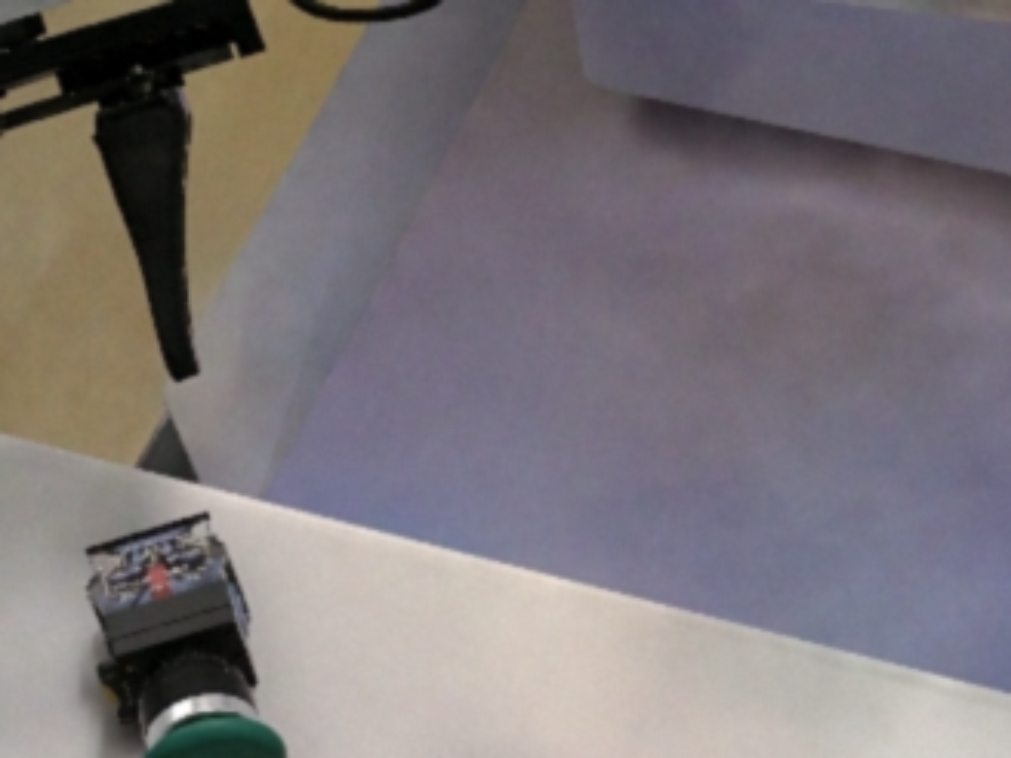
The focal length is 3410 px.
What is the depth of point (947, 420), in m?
1.578
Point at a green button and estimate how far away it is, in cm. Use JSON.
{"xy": [183, 568], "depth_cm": 87.8}
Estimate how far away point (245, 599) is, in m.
0.898
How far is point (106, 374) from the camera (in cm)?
188.7
